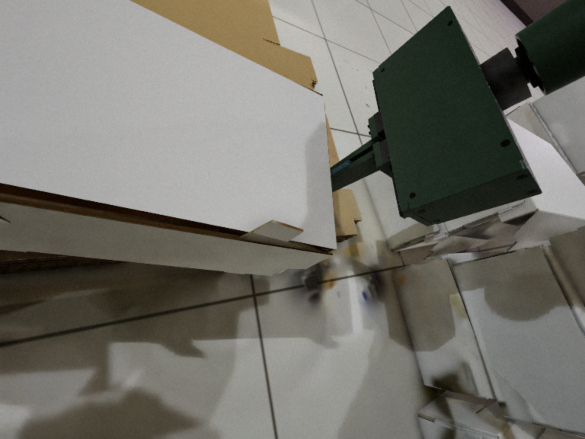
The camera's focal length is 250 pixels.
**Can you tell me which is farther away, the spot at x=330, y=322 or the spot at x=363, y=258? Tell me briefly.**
Looks like the spot at x=363, y=258.

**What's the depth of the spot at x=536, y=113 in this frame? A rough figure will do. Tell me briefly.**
0.53m, roughly.

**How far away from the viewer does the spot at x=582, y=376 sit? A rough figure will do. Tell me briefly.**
About 0.24m.

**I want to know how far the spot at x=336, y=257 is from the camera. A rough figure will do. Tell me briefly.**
Depth: 0.40m.

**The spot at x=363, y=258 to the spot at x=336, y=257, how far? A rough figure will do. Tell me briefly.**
The distance is about 0.06m.

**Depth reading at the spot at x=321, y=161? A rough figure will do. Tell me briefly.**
It's roughly 0.24m from the lens.

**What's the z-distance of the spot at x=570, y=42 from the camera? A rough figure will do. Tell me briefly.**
It's about 0.13m away.

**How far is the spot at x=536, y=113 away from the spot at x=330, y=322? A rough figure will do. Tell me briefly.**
Approximately 0.64m.

